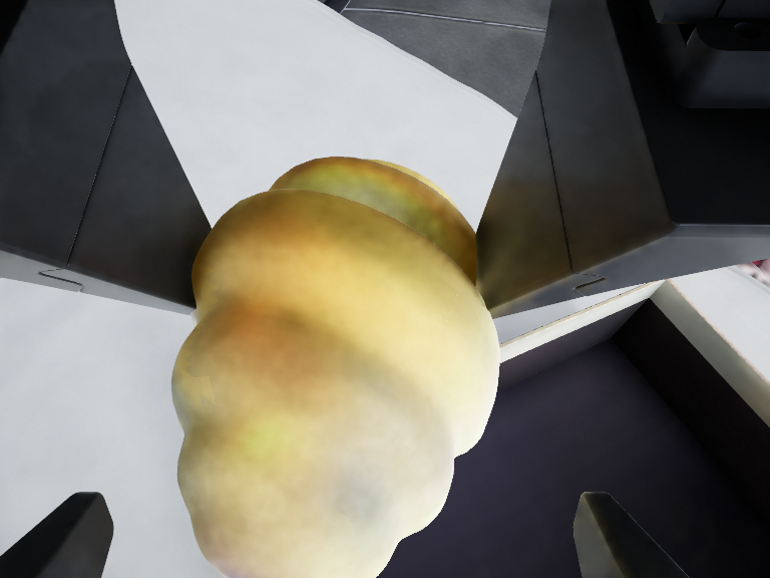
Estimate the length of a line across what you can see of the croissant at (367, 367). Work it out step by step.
Actual size ~ 5.7 cm
Edge pixels: (173, 367), (499, 367)
Apparent size = 499 - 173 = 326 px
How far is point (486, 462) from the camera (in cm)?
29.9
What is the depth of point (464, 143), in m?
0.465
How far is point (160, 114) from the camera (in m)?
0.414
